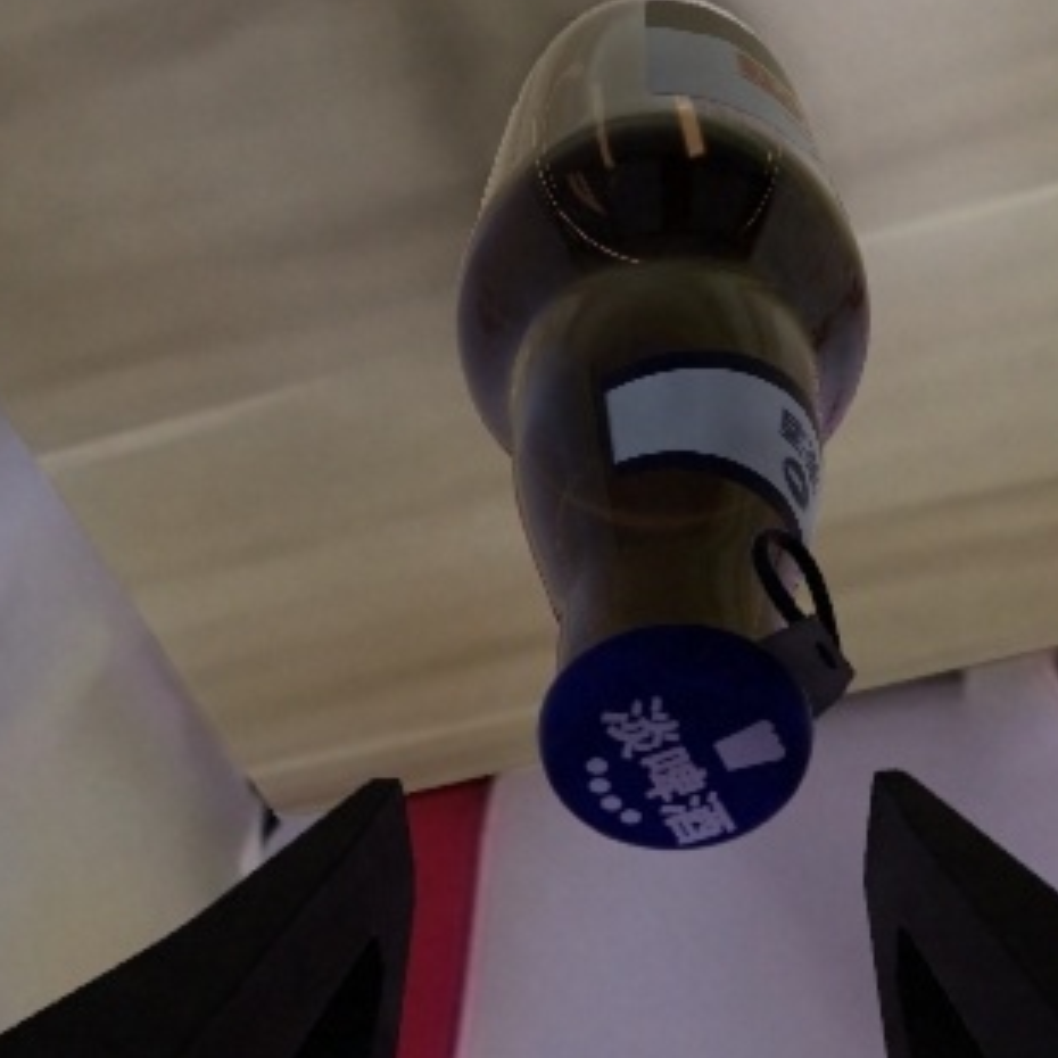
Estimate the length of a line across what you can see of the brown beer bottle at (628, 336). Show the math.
Actual span ≈ 6.7 cm
Endpoints: (467, 385), (863, 266)
Apparent span = √((863 - 467)² + (385 - 266)²) = 413 px
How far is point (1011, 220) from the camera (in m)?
0.311
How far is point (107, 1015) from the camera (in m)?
0.067
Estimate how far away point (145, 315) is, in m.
0.323
